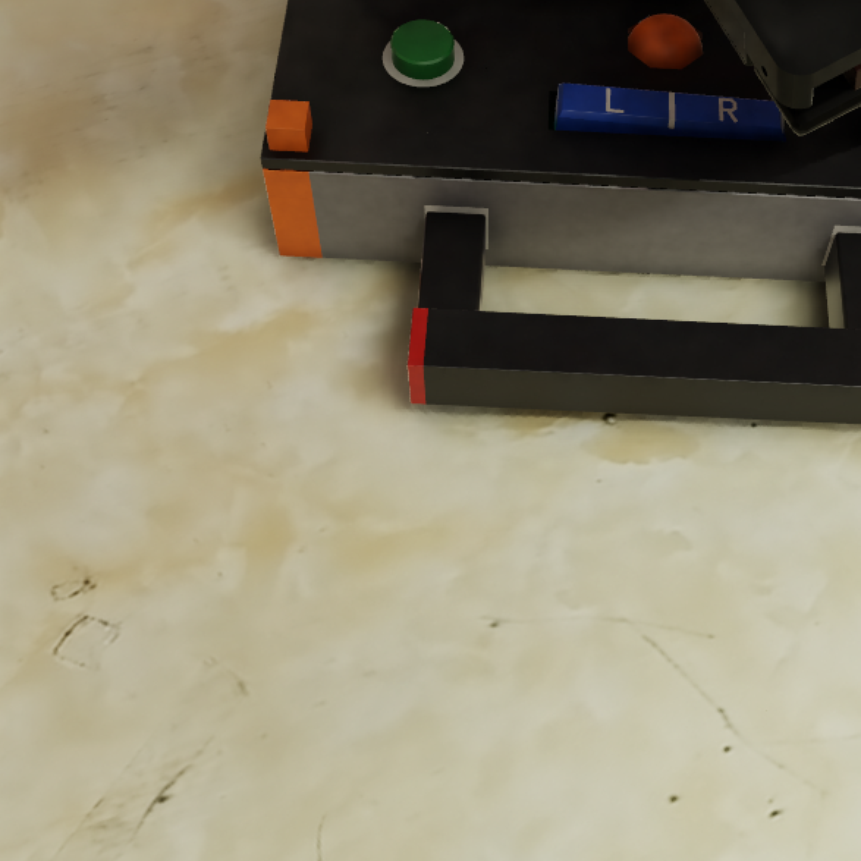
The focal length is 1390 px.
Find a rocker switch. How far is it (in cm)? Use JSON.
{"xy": [615, 112], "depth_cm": 36.4}
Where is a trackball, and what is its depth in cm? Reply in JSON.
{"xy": [665, 49], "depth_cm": 37.9}
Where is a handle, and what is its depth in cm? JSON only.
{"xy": [770, 370], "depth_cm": 35.0}
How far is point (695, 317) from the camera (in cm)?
38.9
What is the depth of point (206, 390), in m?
0.369
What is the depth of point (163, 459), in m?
0.358
